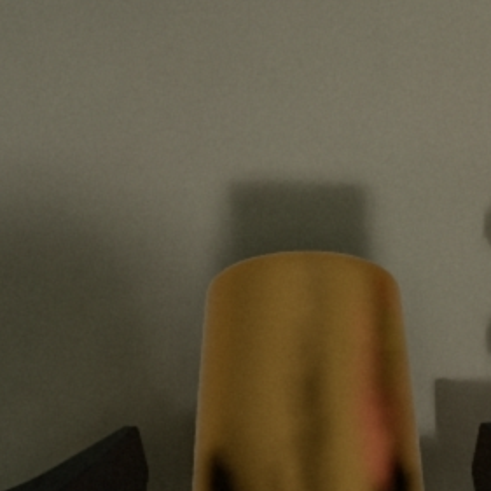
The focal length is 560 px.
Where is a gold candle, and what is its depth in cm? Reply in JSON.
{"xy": [348, 427], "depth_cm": 10.0}
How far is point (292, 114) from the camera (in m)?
0.184
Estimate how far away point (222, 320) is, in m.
0.115
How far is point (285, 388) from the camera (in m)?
0.102
